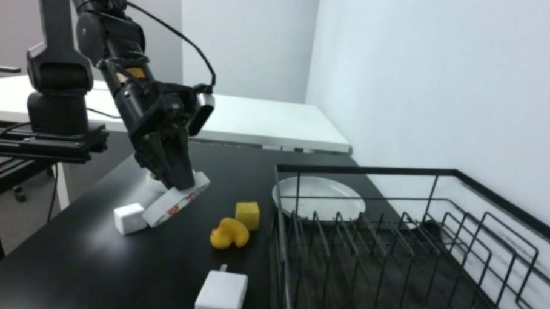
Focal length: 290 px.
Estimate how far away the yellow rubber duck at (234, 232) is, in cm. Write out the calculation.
Real span ≈ 5.2 cm
Edges: (211, 234), (248, 231)
Apparent span = √((248 - 211)² + (234 - 231)²) = 37 px
Distance = focal length × real span / apparent span = 290 × 5.2 / 37 = 40.8 cm
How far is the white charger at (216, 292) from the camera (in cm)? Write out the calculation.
Real span ≈ 4.8 cm
Edges: (201, 288), (243, 299)
Apparent span = √((243 - 201)² + (299 - 288)²) = 43 px
Distance = focal length × real span / apparent span = 290 × 4.8 / 43 = 32.4 cm
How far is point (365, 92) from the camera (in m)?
0.896
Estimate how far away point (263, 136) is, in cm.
91.6
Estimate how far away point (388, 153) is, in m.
0.709
